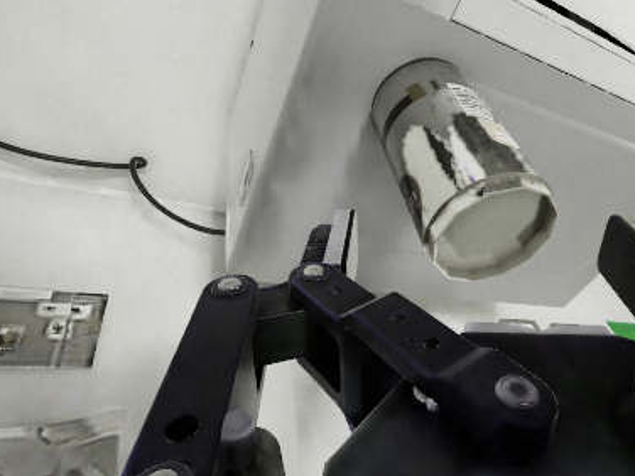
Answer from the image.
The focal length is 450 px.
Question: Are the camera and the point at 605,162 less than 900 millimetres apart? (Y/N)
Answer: Y

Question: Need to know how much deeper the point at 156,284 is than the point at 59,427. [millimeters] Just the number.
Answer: 136

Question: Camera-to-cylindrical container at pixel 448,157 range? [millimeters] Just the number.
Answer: 215

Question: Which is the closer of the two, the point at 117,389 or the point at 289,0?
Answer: point at 289,0

